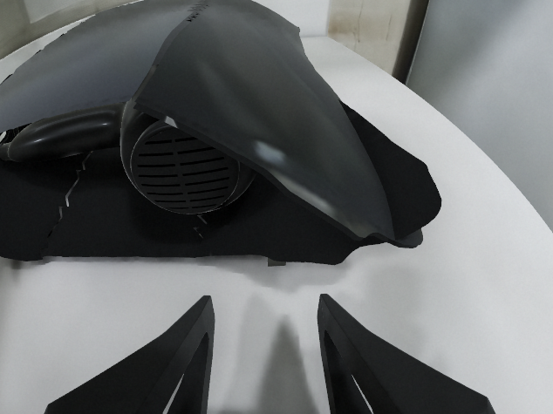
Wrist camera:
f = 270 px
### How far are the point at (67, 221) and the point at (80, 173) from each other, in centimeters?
5.3

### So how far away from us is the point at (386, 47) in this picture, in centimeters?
49.0

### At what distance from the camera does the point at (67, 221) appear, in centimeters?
16.2

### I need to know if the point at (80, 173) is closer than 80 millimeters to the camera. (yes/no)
No.

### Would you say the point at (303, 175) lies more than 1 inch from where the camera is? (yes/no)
Yes.

